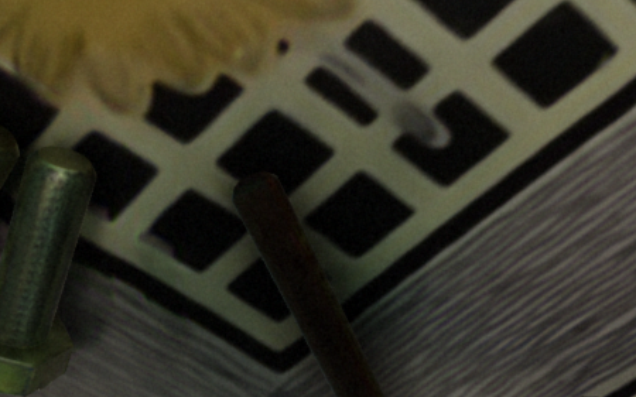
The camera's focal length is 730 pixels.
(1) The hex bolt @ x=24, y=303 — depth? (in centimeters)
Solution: Maybe 12.4 cm.
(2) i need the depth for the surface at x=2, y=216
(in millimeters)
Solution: Roughly 131 mm from the viewpoint.
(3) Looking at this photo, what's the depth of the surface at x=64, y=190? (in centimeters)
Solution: Maybe 11.7 cm.
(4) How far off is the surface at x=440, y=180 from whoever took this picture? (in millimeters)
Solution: I'd say 135 mm.
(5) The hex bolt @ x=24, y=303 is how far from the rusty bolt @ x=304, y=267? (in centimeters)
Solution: Best guess: 5.0 cm.
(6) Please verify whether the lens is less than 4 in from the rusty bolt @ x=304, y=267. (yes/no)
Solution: No.
